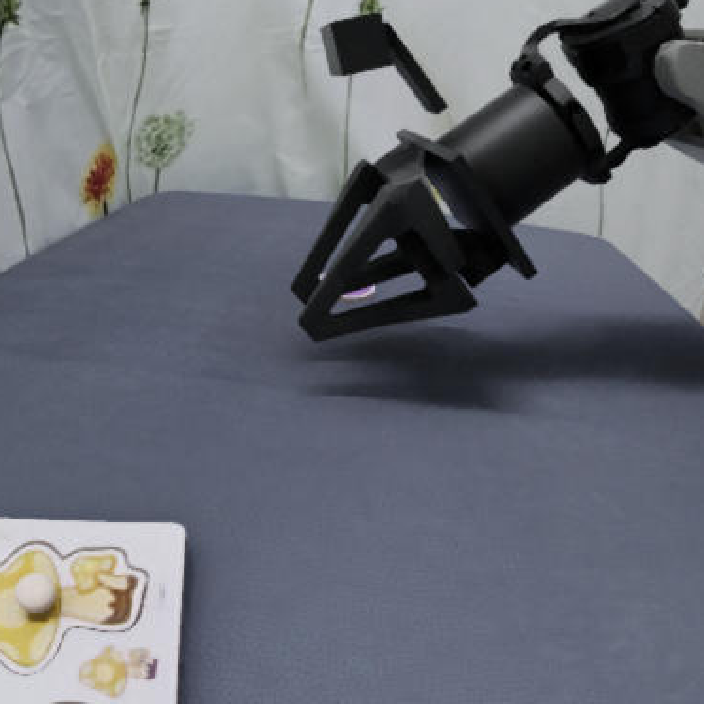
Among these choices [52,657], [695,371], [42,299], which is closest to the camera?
[52,657]

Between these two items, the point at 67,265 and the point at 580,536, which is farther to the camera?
the point at 67,265

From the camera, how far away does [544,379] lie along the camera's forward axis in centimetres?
34.3

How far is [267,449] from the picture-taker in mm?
264

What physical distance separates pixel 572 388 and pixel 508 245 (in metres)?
0.122

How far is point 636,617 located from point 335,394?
18.1cm

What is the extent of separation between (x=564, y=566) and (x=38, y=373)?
277 millimetres

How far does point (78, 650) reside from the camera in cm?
15.0

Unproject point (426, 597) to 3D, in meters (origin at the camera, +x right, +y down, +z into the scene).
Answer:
(0.025, 0.082, 0.193)

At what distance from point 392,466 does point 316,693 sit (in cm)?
11.7

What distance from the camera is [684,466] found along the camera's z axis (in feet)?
0.883

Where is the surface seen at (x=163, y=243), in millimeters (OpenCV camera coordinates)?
(-170, -99, 530)

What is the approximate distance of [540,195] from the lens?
0.273 meters

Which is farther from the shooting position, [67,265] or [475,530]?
[67,265]

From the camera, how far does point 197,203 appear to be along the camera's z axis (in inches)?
26.70

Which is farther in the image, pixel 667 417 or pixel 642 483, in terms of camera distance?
pixel 667 417

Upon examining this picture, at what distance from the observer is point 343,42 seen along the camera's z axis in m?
0.233

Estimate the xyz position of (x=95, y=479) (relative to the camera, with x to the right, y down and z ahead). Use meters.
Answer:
(-0.106, 0.052, 0.233)

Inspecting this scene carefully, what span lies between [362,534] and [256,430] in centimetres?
8.1

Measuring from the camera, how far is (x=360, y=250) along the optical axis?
0.264m

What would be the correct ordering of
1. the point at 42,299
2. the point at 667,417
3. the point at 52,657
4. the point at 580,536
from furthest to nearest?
the point at 42,299 → the point at 667,417 → the point at 580,536 → the point at 52,657

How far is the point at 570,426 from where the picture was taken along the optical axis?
0.298 meters

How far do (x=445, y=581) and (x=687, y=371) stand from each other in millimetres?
266
